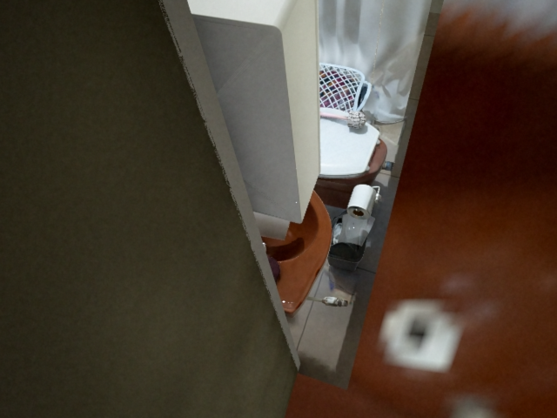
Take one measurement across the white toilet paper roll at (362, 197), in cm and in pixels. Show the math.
True size ≈ 13.5 cm
Opposite edges: (356, 218), (367, 185)
Apparent size = √((367 − 356)² + (218 − 185)²) = 35 px
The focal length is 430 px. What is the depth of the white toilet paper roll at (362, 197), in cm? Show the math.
Depth = focal length × true size ÷ apparent size = 430 × 13.5 ÷ 35 = 165.9 cm
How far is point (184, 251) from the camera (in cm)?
45.8
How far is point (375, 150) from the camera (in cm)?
193.7
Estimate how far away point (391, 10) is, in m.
2.01
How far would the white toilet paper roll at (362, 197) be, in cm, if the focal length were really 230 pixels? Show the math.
Depth = focal length × true size ÷ apparent size = 230 × 13.5 ÷ 35 = 88.7 cm
